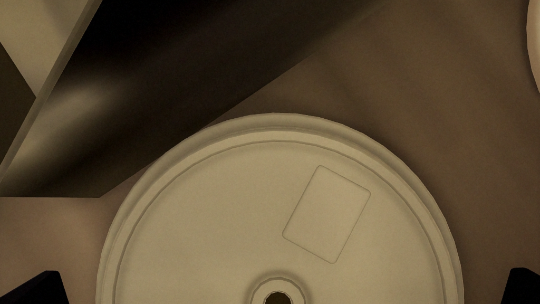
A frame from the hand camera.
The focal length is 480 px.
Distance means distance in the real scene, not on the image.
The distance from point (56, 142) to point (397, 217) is 7.4 centimeters.
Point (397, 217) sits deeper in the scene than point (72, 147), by 2.3 centimeters.
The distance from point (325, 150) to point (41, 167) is 6.0 centimeters.
